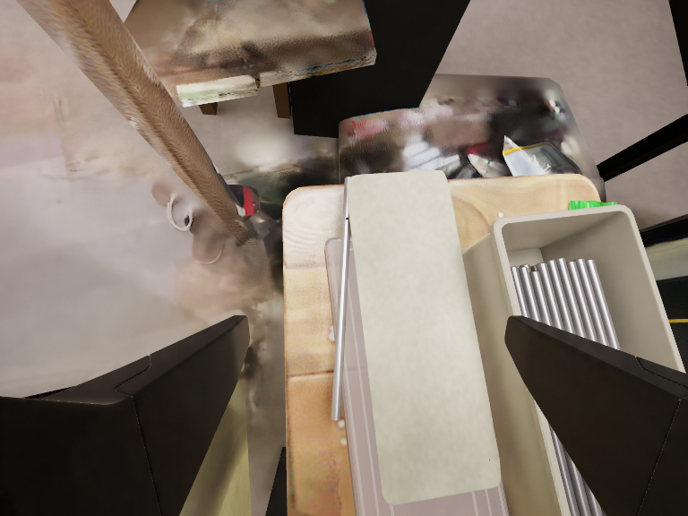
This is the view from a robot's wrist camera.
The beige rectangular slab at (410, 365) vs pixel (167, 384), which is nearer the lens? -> pixel (167, 384)
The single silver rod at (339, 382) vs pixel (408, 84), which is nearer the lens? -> the single silver rod at (339, 382)
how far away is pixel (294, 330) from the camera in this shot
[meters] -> around 0.287 m
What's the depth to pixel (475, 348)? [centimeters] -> around 26.0 cm
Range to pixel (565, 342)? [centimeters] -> around 8.2 cm
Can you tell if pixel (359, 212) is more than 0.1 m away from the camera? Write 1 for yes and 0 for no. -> 1
